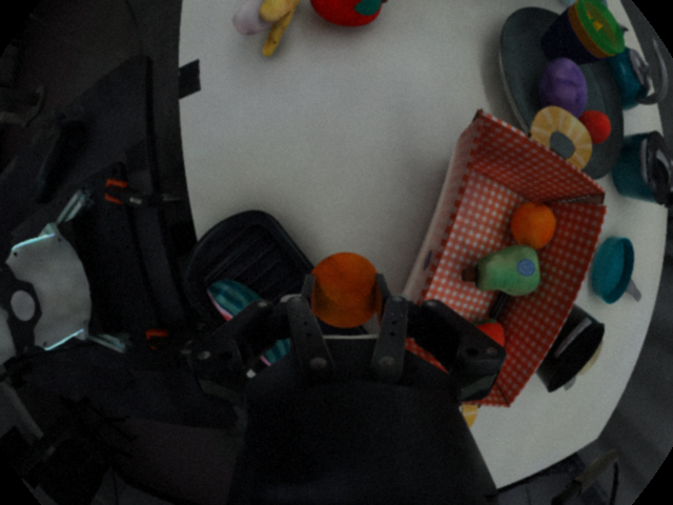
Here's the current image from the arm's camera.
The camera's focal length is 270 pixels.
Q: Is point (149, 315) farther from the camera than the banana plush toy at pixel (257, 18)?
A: Yes
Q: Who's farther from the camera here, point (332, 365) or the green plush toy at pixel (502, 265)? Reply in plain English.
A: Of point (332, 365) and the green plush toy at pixel (502, 265), the one farther from the camera is the green plush toy at pixel (502, 265).
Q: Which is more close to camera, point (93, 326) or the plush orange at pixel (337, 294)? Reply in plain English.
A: Out of point (93, 326) and the plush orange at pixel (337, 294), closest to the camera is the plush orange at pixel (337, 294).
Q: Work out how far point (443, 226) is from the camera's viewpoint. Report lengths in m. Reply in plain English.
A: Point (443, 226) sits 0.202 m from the camera.
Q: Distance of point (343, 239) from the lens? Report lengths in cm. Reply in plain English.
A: The estimated depth of point (343, 239) from the camera is 29.7 cm.
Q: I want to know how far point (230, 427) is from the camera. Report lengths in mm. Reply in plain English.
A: Point (230, 427) is at a depth of 355 mm.
